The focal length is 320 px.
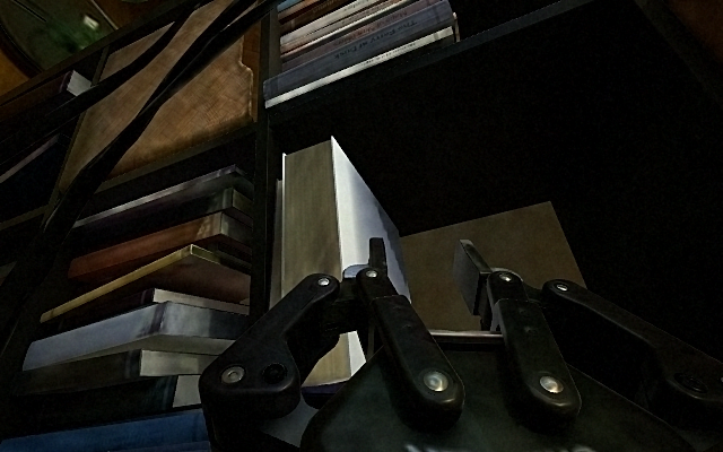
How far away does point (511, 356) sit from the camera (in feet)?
0.27

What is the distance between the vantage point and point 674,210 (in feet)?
0.87

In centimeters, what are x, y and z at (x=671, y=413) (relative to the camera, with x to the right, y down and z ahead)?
(7.4, 4.5, 7.7)

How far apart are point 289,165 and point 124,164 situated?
0.927 ft

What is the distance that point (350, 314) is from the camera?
0.12 m

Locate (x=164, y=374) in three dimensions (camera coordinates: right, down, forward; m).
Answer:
(-0.203, 0.153, 0.331)

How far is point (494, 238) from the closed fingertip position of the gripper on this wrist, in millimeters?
501

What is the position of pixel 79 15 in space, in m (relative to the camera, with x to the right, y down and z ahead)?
(-0.826, -0.618, 0.942)

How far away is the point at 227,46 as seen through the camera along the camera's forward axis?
2.70 inches

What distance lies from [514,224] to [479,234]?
6.6cm

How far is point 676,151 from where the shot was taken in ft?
0.81

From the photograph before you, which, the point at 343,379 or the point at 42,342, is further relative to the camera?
the point at 42,342

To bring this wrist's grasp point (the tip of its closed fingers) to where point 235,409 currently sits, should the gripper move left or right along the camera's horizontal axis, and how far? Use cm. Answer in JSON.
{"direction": "left", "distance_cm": 5.9}

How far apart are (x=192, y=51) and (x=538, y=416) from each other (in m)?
0.11

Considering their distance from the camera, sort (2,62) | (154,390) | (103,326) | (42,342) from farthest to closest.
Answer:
(2,62), (42,342), (103,326), (154,390)

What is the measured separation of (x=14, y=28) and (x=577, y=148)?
4.052 ft

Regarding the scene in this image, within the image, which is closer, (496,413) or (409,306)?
(496,413)

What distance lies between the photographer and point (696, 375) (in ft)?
0.26

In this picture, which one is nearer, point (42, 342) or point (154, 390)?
point (154, 390)

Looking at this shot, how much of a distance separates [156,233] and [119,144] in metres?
0.39

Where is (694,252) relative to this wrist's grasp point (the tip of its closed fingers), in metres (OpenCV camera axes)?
(0.236, 0.006, 0.085)

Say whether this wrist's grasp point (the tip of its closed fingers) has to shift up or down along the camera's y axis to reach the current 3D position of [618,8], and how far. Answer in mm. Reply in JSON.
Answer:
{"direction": "up", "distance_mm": 198}

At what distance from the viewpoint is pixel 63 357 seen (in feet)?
1.17

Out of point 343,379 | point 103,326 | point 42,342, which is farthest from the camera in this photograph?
point 42,342

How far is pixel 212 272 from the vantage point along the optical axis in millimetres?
402

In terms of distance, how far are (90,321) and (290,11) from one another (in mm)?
475

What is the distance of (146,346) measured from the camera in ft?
1.18
